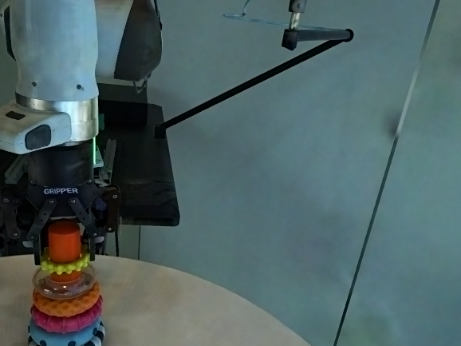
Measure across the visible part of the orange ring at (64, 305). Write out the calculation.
Physical span ~ 8.3 cm
Edges: (35, 304), (99, 296)
Span in pixels = sqrt((99 - 35)**2 + (304 - 296)**2) = 64 px
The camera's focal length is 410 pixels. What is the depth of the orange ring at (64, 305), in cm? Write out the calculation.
Depth = focal length * physical span / span in pixels = 410 * 8.3 / 64 = 53.2 cm
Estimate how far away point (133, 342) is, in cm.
62.8
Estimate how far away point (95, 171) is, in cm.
105.8
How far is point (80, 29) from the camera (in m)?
0.413
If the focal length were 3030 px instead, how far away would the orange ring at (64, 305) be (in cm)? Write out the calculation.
Depth = focal length * physical span / span in pixels = 3030 * 8.3 / 64 = 393.0 cm
